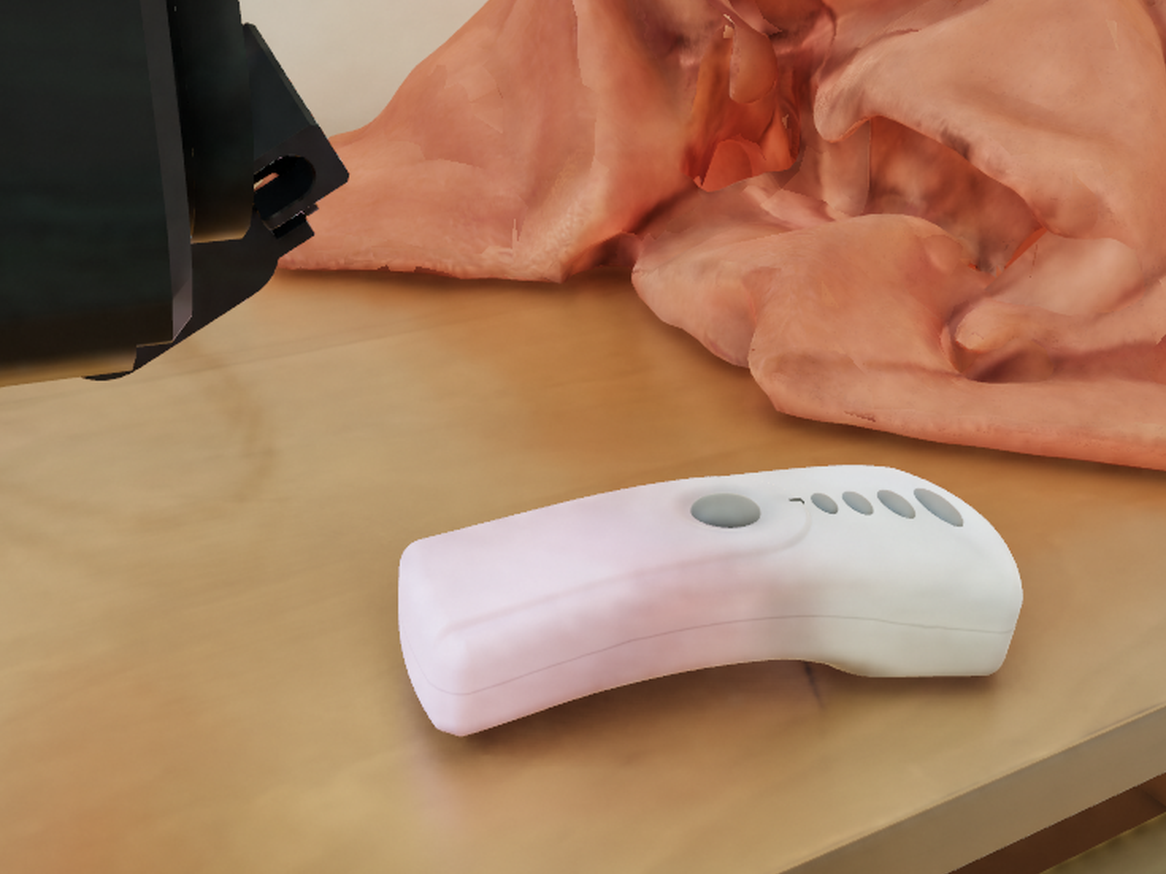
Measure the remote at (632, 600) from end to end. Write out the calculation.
Actual size ≈ 13.1 cm
Edge pixels: (400, 627), (1013, 556)
Size in the image = √((1013 − 400)² + (627 − 556)²) = 617 px
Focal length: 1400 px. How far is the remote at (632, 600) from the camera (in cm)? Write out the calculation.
Depth = focal length × actual size / size in the image = 1400 × 13.1 / 617 = 29.7 cm
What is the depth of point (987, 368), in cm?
42.0
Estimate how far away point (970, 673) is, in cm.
30.3
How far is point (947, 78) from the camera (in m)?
0.432
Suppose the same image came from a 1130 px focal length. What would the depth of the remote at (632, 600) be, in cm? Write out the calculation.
Depth = focal length × actual size / size in the image = 1130 × 13.1 / 617 = 24.0 cm
